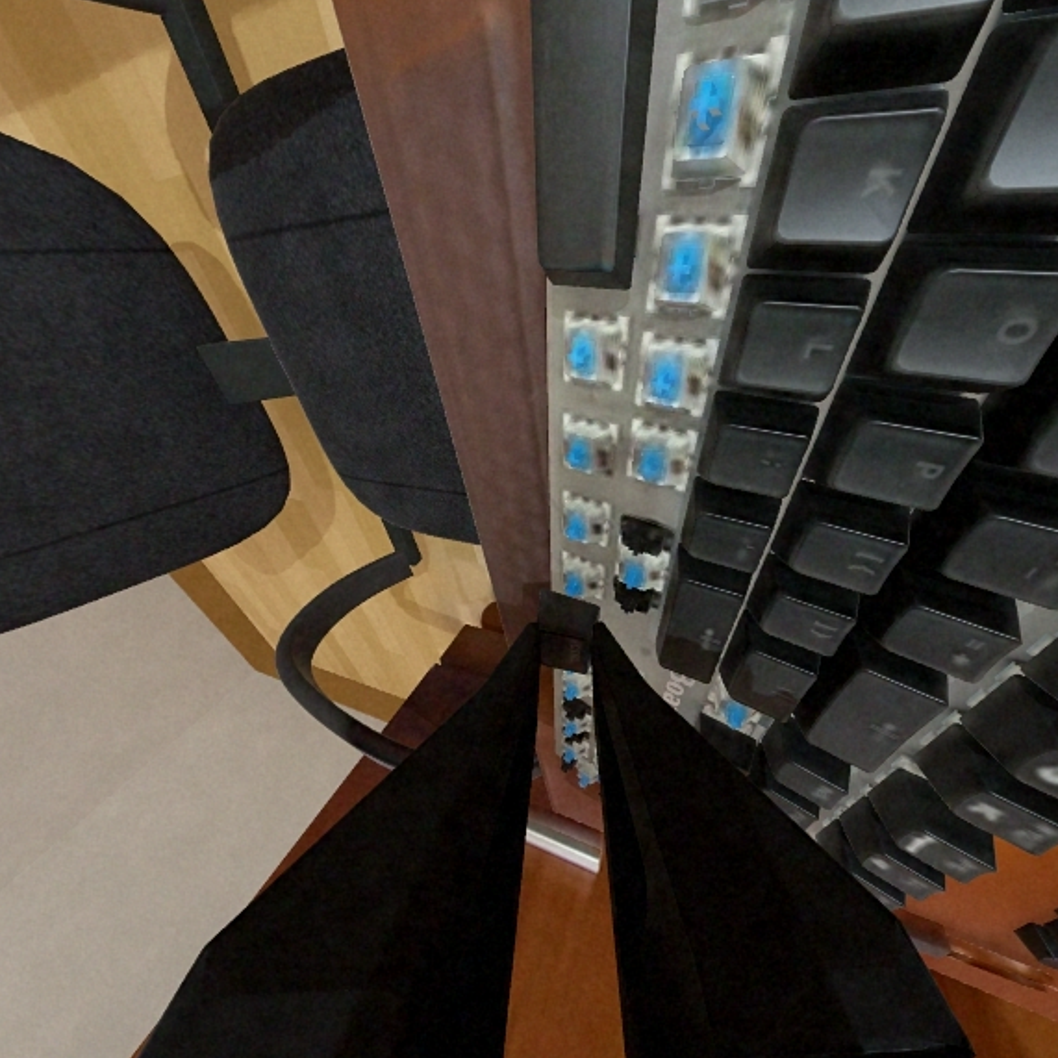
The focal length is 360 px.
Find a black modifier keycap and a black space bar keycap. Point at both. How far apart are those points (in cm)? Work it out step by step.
Black modifier keycap: at (577, 616), depth ≈ 9.9 cm
Black space bar keycap: at (617, 0), depth ≈ 4.7 cm
Difference in the image plane ≈ 9.6 cm
Depth difference = 9.9 - 4.7 = 5.2 cm
Distance = √(difference in the image plane² + depth difference²) = √(9.6² + 5.2²) = 10.9 cm
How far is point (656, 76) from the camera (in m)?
0.058
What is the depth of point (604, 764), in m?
0.081
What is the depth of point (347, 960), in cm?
2.9
